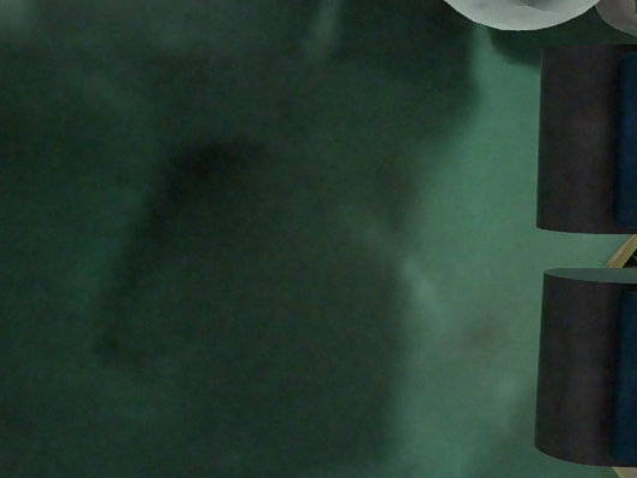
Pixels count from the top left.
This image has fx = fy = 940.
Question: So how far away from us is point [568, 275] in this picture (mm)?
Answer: 128 millimeters

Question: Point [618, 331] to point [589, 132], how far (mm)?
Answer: 26 millimeters

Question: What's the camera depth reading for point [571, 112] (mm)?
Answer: 122 millimeters

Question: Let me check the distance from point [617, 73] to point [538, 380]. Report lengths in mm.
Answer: 43 millimeters

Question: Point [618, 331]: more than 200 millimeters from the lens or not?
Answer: no

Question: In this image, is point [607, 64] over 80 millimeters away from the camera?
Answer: yes

